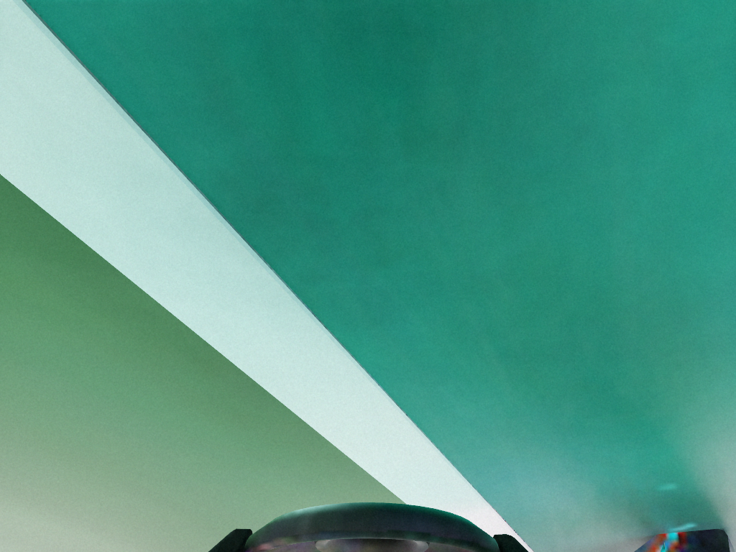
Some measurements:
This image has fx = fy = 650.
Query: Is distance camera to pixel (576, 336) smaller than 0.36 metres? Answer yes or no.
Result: yes
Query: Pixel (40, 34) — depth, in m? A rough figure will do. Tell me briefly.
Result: It's roughly 0.10 metres from the lens.
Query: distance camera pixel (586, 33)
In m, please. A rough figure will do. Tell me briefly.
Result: 0.09 metres or so.
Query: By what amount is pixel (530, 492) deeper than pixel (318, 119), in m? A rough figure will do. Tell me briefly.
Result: by 0.14 metres
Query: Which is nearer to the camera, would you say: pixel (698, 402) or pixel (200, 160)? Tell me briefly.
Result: Pixel (200, 160) sits closer.
